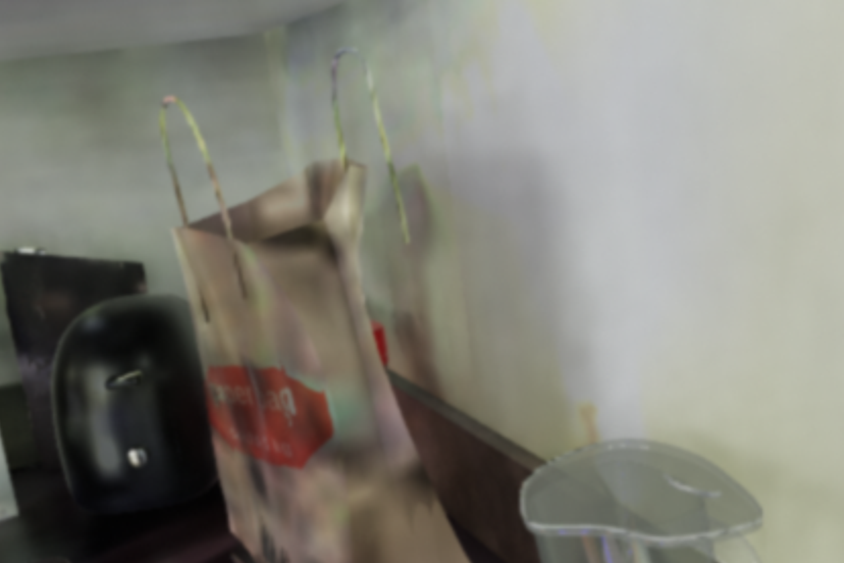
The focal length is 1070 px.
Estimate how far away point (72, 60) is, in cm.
121.5
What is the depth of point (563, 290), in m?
0.703
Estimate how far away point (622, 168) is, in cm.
60.4
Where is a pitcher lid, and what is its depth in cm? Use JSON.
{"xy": [624, 480], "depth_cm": 52.3}
